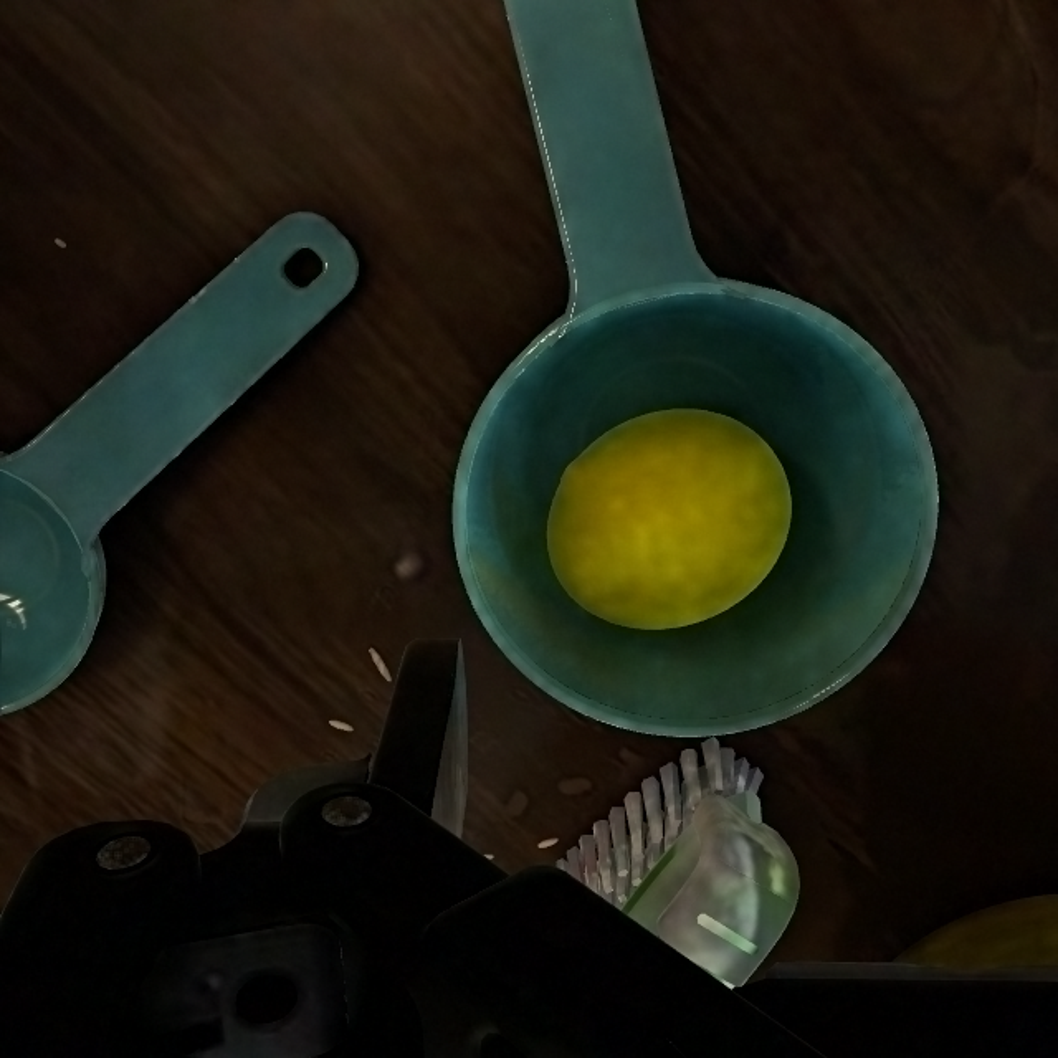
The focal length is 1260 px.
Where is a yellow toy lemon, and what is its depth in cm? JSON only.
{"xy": [691, 536], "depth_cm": 24.8}
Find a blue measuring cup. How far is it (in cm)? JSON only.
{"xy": [252, 295], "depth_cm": 27.2}
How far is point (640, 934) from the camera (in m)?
0.087
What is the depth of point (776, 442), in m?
0.287
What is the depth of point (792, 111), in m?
0.267
